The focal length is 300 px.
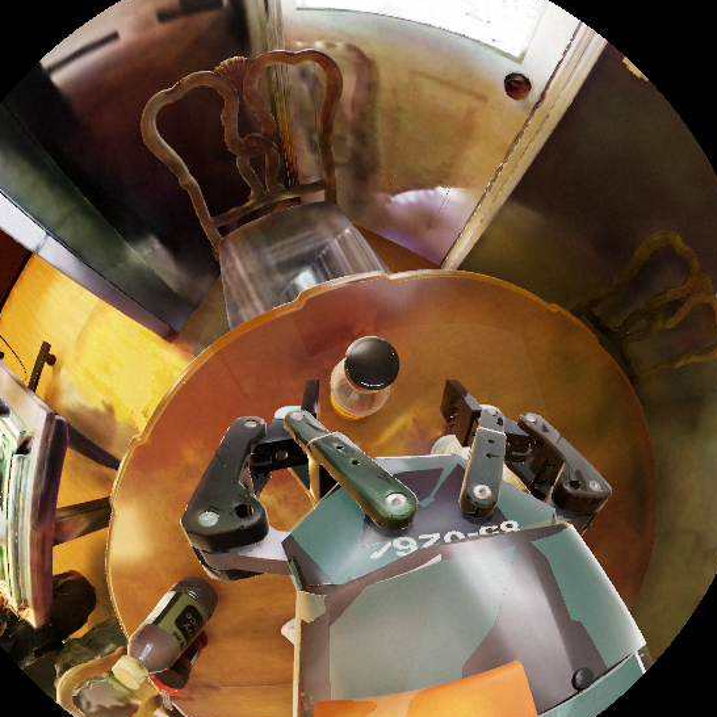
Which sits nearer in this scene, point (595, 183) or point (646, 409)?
point (595, 183)

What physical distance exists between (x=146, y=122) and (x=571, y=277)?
4.537 feet

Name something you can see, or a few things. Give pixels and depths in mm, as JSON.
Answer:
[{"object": "wooden chair", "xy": [258, 273], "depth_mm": 734}, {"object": "dark bottle", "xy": [177, 608], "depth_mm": 210}]

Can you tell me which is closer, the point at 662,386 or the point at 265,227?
the point at 265,227

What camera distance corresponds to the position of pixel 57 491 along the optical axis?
0.342 m

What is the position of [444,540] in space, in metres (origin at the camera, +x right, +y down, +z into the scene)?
(0.023, 0.046, 0.064)

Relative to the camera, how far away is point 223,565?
62mm

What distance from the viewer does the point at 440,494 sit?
0.080m

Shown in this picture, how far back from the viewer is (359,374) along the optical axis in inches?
7.28

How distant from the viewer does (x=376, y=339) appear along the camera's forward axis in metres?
0.191

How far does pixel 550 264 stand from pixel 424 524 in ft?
3.930

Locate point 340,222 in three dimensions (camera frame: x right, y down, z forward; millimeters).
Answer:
(-46, -394, 798)

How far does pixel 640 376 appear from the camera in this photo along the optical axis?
0.744 m

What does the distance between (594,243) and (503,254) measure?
14.96 inches

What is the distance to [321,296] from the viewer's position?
1.363 ft

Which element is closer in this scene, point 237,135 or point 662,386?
point 237,135

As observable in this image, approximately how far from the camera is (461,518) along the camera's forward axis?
7.1 cm

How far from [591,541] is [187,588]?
673 millimetres
